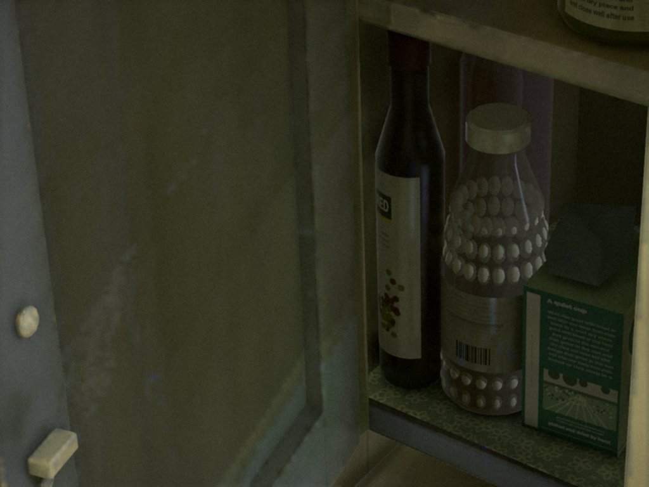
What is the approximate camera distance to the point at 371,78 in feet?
3.90

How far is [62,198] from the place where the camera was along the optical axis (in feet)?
2.76

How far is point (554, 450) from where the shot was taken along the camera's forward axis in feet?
4.00

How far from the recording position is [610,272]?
117.0 cm

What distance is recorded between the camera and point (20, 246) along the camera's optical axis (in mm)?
800

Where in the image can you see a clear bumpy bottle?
(494, 269)

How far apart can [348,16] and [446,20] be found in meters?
0.06

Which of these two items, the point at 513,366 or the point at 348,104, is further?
the point at 513,366

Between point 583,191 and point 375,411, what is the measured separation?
29.7cm

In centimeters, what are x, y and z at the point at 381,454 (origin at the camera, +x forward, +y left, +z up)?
(139.3, -4.1, -15.4)

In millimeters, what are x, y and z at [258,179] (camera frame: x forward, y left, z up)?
(1043, 36, 35)

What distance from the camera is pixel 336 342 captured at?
1.19 meters

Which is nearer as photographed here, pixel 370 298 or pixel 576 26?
pixel 576 26

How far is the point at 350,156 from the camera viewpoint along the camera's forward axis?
3.776 ft

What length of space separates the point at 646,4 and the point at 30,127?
0.38 m

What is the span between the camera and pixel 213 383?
1.04m

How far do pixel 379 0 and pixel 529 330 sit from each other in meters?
0.24
